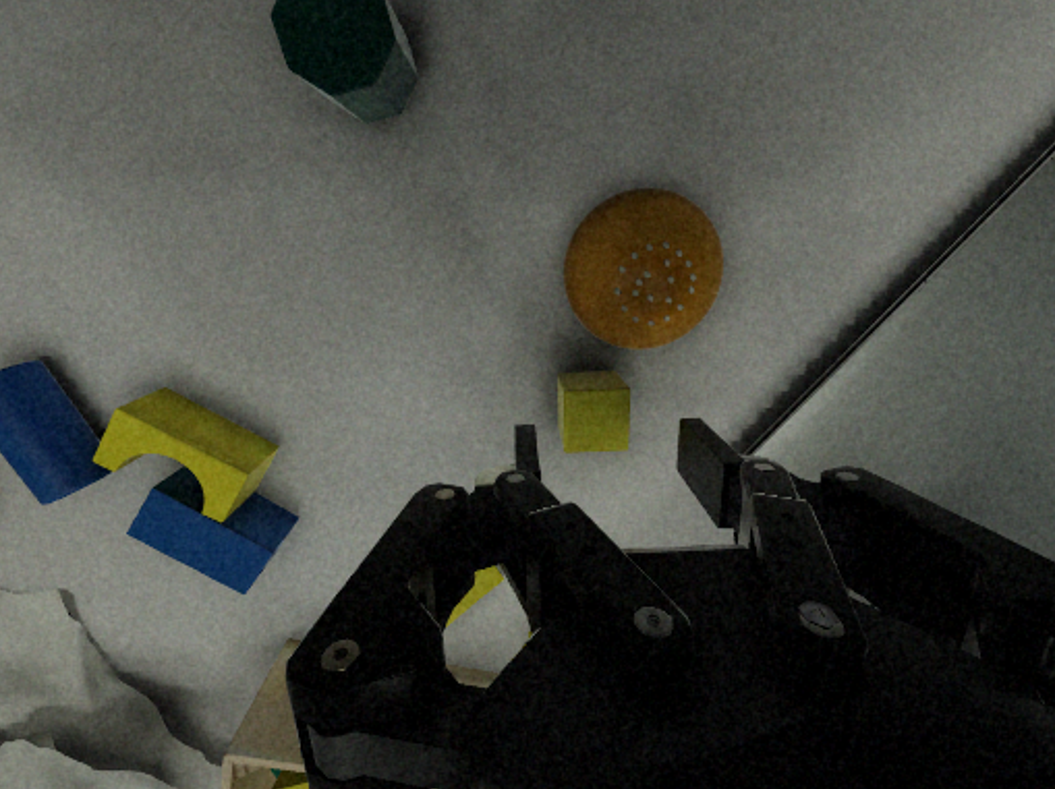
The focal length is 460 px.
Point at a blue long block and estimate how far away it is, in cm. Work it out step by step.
Position in the image: (245, 539)
Edges: (149, 491), (273, 556)
Size in pixels = √((273 - 149)² + (556 - 491)²) = 140 px
Physical size ≈ 6.1 cm
Distance from the camera = focal length · physical size / size in pixels = 460 · 6.1 / 140 = 20.0 cm
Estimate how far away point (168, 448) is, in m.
0.201
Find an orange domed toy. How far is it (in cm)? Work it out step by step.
Position in the image: (647, 247)
Edges: (643, 186), (643, 349)
Size in pixels = 349 - 186 = 163 px
Physical size ≈ 7.1 cm
Distance from the camera = focal length · physical size / size in pixels = 460 · 7.1 / 163 = 20.0 cm
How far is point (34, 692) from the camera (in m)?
0.253
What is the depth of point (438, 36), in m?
0.187
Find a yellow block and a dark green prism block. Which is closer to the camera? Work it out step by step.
Yellow block: pixel (597, 411), depth ≈ 20.2 cm
Dark green prism block: pixel (332, 23), depth ≈ 15.1 cm
Depths: 15.1 < 20.2
Closer: dark green prism block
